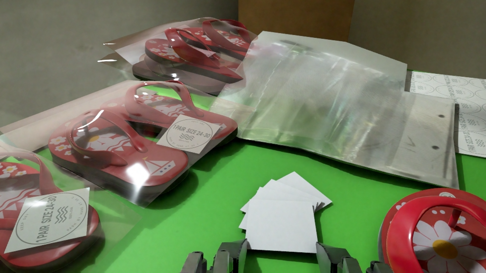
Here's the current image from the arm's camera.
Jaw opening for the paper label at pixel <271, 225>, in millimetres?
About 50 mm.
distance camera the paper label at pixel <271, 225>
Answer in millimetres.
That's 243 mm.
